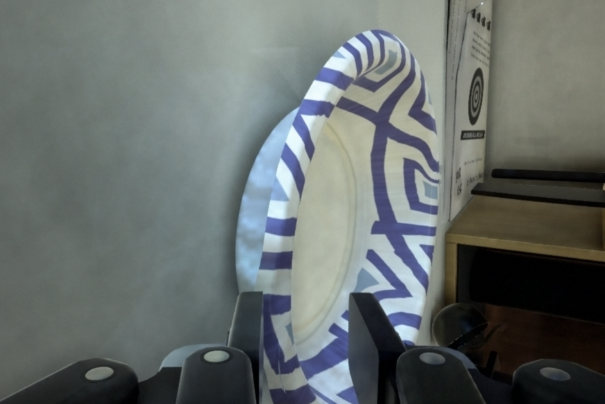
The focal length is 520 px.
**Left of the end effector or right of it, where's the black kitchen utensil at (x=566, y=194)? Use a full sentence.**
The side of the gripper that the black kitchen utensil at (x=566, y=194) is on is the right.

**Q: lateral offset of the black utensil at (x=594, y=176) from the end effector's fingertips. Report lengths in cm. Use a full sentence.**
The left/right gap between the gripper fingers and the black utensil at (x=594, y=176) measures 24.7 centimetres right.

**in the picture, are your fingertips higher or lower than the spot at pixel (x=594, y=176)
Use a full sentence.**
In the picture, the fingertips appear lower than the spot at pixel (x=594, y=176).

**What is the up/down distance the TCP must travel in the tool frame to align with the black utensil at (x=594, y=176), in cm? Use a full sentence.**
Seen from the wrist camera, the black utensil at (x=594, y=176) sits off the gripper axis vertically, at 0.6 centimetres up.

